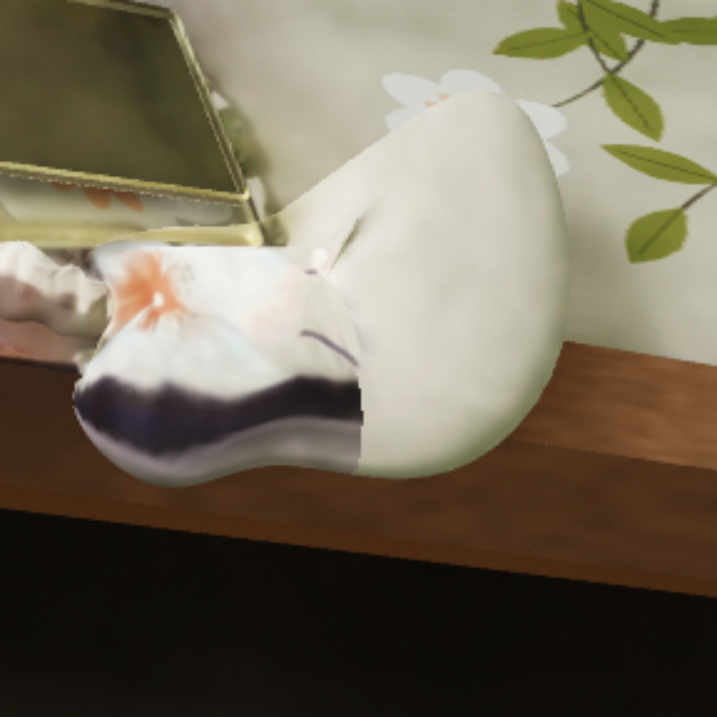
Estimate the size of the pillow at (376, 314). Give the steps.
Actual size ≈ 32.1 cm
Opposite edges: (89, 435), (567, 235)
Size in pixels = √((567 − 89)² + (435 − 235)²) = 518 px
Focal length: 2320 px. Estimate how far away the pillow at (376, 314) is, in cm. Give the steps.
Depth = focal length × actual size / size in pixels = 2320 × 32.1 / 518 = 143.8 cm
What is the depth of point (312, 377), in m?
1.318
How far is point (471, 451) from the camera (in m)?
1.343
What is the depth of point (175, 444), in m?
1.302
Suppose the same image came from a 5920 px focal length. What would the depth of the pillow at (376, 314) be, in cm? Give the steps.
Depth = focal length × actual size / size in pixels = 5920 × 32.1 / 518 = 366.9 cm
